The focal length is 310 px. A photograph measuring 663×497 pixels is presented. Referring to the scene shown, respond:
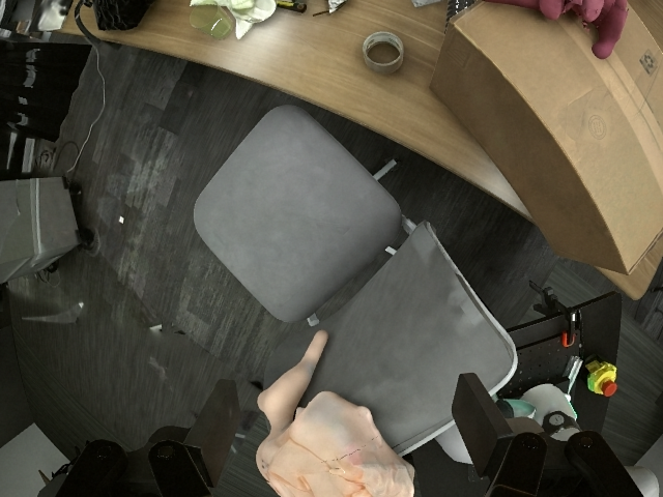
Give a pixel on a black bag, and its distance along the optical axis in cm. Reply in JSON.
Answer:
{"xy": [128, 20], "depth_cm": 57.8}

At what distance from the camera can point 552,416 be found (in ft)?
1.484

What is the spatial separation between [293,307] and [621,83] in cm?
89.8

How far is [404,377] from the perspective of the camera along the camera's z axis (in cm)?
38.8

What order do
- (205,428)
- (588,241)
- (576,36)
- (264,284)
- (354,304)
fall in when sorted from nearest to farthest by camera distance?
(205,428)
(576,36)
(588,241)
(354,304)
(264,284)

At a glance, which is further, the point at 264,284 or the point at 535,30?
the point at 264,284

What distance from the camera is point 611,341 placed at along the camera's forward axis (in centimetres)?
54.0

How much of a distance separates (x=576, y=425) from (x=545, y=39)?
0.676 m

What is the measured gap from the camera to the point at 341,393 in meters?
0.440

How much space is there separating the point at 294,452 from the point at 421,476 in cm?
58.2

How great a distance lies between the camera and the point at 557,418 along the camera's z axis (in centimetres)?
44.0

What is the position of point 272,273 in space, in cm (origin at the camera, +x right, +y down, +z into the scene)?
(-16.3, 7.1, 85.7)

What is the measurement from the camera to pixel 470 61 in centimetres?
36.1

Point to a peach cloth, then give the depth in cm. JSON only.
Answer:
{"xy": [351, 459], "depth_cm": 32.4}

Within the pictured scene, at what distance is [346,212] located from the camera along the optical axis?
78.7 cm

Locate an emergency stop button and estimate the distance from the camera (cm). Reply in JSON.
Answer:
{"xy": [601, 372], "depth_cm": 49.4}

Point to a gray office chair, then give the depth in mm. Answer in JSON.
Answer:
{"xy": [313, 189], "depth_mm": 790}

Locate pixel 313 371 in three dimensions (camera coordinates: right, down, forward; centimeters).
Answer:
(-3.2, 22.0, 52.9)

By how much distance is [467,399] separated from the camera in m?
0.097

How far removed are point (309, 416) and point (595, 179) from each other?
20.46 inches

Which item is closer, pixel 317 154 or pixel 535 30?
pixel 535 30
